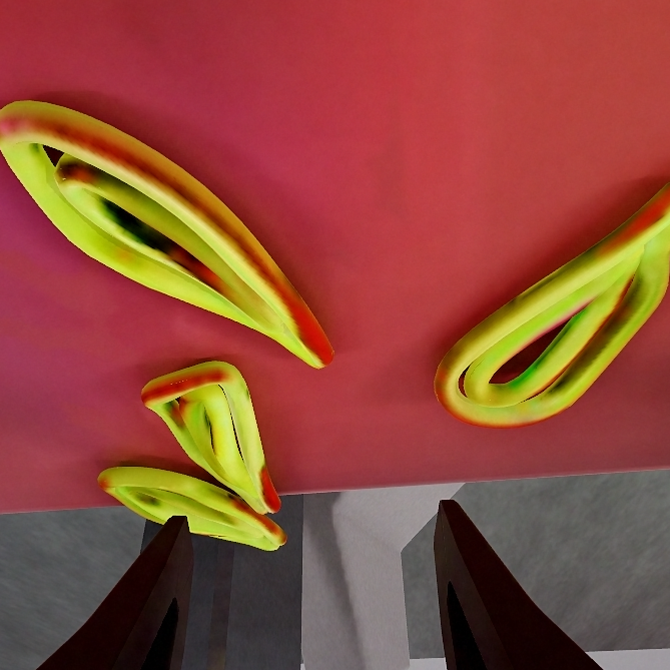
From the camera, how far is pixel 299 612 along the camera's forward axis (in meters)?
0.608

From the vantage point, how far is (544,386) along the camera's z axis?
15.6 cm

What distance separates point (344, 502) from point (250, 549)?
0.208m

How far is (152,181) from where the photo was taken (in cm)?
10.8

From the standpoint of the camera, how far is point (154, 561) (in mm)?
109

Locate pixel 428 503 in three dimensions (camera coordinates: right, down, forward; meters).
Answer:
(0.124, 0.224, 0.853)

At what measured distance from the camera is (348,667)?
71.5 centimetres

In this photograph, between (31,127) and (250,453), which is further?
(250,453)

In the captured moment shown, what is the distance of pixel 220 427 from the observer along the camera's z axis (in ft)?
0.538

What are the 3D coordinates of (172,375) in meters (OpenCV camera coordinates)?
(-0.040, 0.010, 0.156)

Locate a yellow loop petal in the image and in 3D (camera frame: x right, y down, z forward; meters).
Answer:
(197, 443), at (-0.038, 0.030, 0.176)

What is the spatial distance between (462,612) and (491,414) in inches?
2.21

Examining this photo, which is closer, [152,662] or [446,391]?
[152,662]

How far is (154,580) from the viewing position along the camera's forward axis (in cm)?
10.4

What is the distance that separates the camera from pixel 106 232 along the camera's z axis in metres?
0.125

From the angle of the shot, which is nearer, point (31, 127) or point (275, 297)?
point (31, 127)

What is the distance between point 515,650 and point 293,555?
582 millimetres

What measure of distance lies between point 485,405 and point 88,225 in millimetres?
101
